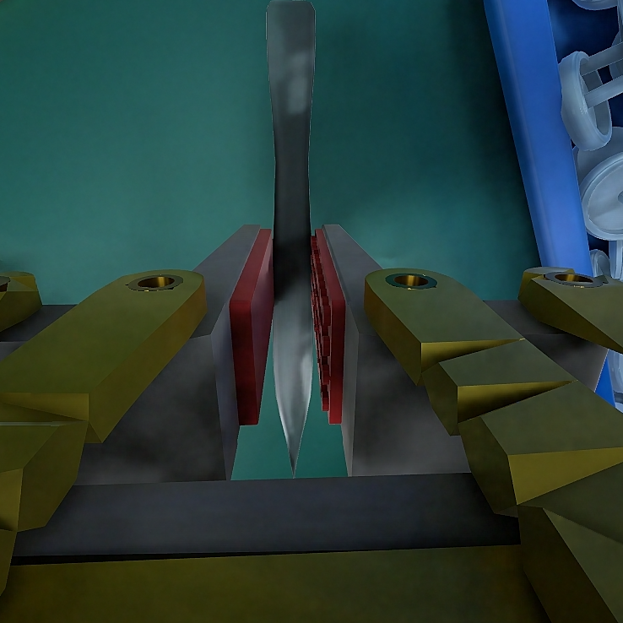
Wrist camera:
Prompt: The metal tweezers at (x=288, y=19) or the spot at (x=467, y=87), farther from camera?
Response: The more distant is the spot at (x=467, y=87).

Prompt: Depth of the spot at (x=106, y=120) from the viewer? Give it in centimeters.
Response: 15.4 cm.

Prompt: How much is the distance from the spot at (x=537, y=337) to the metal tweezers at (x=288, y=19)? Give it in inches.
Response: About 3.4 in.

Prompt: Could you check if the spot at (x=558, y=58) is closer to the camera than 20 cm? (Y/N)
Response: Y

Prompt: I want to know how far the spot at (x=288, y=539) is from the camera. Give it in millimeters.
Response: Maybe 22 mm.

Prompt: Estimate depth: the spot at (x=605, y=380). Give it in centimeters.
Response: Depth: 16.8 cm.

